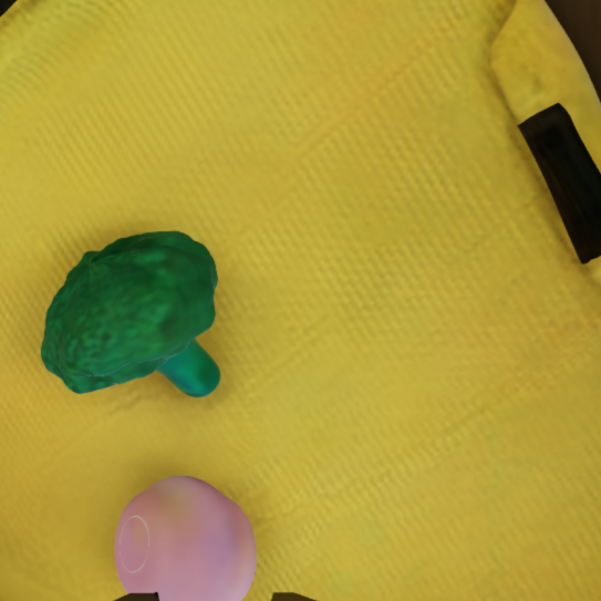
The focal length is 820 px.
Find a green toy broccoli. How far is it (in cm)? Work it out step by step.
Pixel: (117, 324)
Edge pixels: (46, 313), (215, 313)
Size in the image = 215 - 46 = 169 px
True size ~ 4.6 cm
Distance = focal length * true size / size in the image = 820 * 4.6 / 169 = 22.3 cm
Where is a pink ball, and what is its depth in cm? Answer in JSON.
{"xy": [174, 538], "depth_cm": 22.1}
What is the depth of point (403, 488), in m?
0.262
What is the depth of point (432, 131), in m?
0.259
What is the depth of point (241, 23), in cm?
25.7
